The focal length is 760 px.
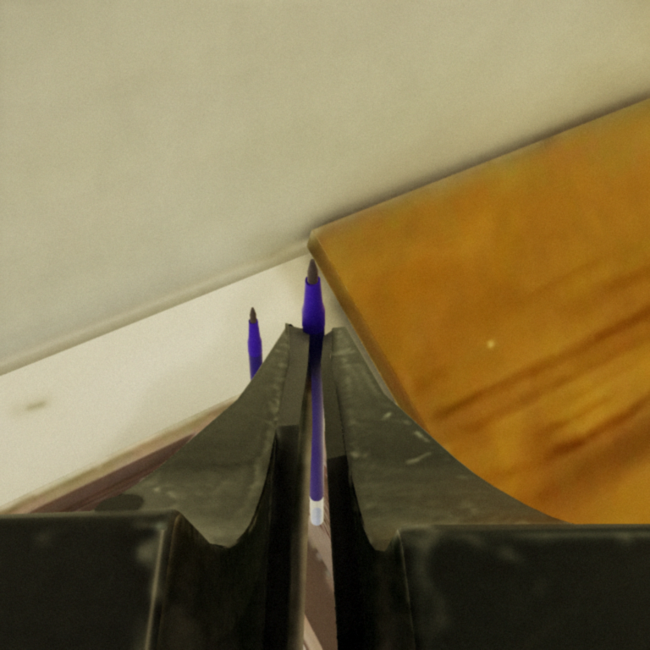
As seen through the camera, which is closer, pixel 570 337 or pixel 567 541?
pixel 567 541

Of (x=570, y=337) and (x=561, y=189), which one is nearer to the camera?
(x=570, y=337)

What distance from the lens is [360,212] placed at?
359mm

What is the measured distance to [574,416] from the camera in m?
0.338

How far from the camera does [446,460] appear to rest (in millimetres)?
85

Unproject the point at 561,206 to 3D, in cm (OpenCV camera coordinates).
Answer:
(11.8, -5.9, 38.0)

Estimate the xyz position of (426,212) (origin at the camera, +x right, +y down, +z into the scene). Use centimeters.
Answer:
(4.8, -5.4, 36.5)

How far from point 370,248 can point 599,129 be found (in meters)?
0.151

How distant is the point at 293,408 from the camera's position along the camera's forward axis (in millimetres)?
101

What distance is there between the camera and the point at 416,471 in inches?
3.26

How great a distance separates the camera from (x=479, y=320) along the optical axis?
0.348 meters

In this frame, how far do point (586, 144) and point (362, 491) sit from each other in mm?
365

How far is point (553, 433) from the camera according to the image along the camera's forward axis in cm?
33.3

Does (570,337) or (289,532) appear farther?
(570,337)

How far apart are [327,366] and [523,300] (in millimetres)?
255

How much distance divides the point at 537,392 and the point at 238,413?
10.25 inches

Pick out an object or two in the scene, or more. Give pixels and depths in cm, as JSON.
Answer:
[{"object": "pen refill", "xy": [252, 348], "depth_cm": 22.1}]

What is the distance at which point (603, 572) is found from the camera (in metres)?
0.033
